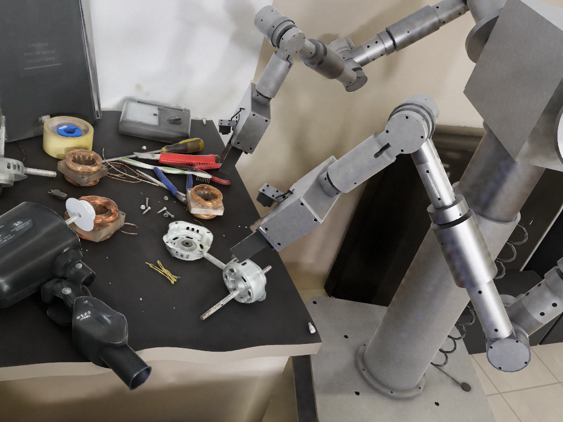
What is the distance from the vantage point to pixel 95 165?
1132 millimetres

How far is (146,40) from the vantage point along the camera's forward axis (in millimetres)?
1387

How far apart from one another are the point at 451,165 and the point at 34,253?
1.318 meters

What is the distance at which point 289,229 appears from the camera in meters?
0.763

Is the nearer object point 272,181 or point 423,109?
point 423,109

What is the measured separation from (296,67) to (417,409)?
0.944 metres

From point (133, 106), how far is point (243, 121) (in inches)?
14.97

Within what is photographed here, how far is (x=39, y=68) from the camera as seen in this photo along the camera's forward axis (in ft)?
3.967

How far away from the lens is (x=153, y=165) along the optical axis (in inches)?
50.18

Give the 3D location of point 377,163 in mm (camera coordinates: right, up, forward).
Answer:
(122, 60, 735)

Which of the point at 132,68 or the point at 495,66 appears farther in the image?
the point at 132,68

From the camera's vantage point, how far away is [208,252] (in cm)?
108.5

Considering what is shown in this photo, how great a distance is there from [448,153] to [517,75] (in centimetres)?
71.7

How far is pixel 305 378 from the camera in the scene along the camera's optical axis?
1.625m

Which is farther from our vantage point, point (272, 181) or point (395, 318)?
point (272, 181)

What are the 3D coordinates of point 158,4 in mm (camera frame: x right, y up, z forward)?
(-284, 477, 1345)

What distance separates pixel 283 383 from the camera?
5.872ft
